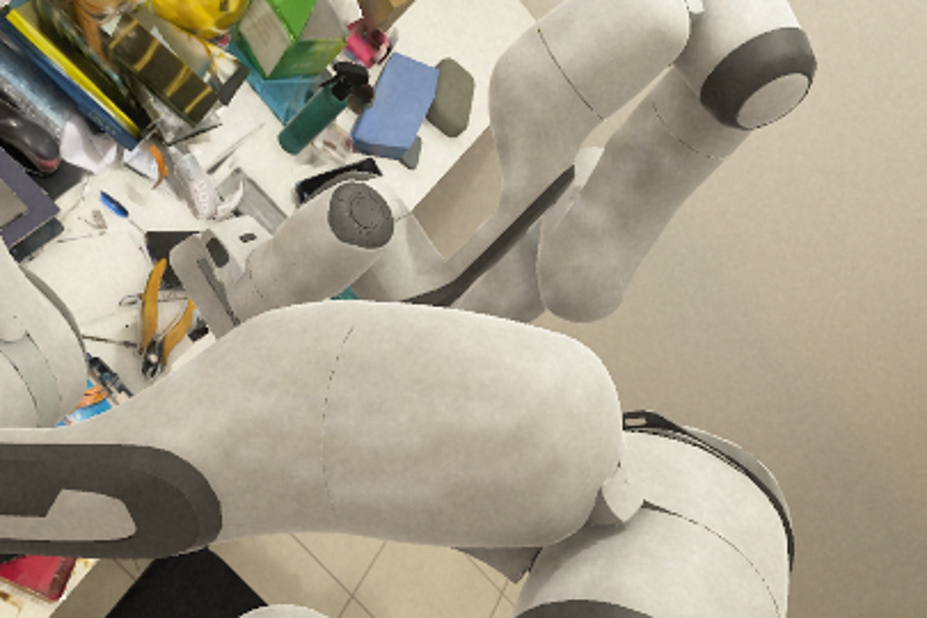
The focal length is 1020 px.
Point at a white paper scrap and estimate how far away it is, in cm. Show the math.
Position in the image: (78, 133)
Edges: (61, 131), (112, 162)
Apparent size = sqrt((112 - 61)^2 + (162 - 131)^2) = 60 px
Real size ≈ 7.0 cm
Depth = focal length * real size / apparent size = 1020 * 7.0 / 60 = 119.0 cm
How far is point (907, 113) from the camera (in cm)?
204.1
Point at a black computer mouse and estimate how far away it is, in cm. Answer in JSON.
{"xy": [10, 133], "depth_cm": 114.1}
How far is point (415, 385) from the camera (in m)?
0.416
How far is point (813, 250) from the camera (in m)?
2.279
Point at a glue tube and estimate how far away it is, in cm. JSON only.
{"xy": [200, 179], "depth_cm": 130.0}
